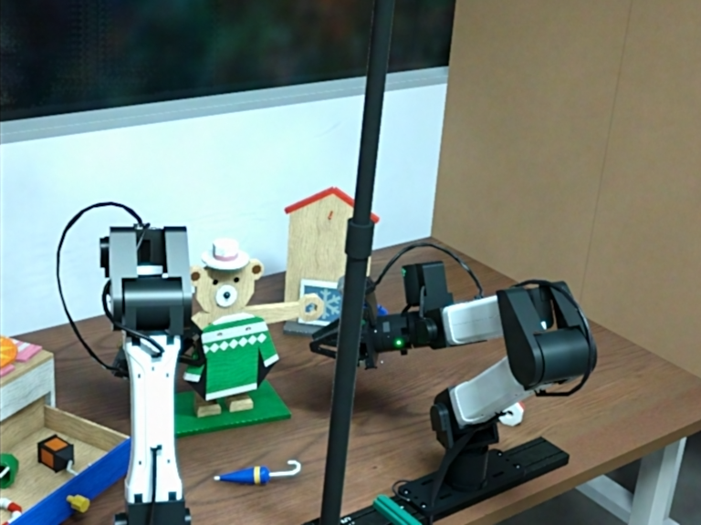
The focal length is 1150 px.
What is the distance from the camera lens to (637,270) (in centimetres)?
214.4

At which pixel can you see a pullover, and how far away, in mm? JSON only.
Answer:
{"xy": [239, 355], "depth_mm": 1768}

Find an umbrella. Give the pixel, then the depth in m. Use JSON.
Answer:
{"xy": [256, 473], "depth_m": 1.663}

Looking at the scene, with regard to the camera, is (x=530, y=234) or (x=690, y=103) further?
(x=530, y=234)

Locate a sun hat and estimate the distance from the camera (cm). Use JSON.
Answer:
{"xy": [224, 251], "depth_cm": 172.0}

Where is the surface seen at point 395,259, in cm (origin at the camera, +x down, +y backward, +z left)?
(-0.5, -166.5, -6.6)

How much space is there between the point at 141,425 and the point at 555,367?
49.9 cm

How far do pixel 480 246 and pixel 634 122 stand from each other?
0.509 metres

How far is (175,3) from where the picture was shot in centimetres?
205.9

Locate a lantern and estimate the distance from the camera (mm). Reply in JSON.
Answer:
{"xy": [57, 456], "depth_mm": 1630}

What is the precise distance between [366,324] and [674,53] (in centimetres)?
76.1

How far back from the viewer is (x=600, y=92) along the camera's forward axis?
84.02 inches

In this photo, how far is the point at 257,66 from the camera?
7.279ft

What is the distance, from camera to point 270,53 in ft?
7.304

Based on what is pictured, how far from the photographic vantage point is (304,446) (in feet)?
5.833

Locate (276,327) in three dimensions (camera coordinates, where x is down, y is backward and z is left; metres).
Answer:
(0.122, -2.137, 0.139)

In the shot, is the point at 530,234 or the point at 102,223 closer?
the point at 102,223

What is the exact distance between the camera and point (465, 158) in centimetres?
246.0

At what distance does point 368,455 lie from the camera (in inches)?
69.60

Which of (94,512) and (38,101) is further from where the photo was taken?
(38,101)

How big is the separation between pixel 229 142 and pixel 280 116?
0.397 ft
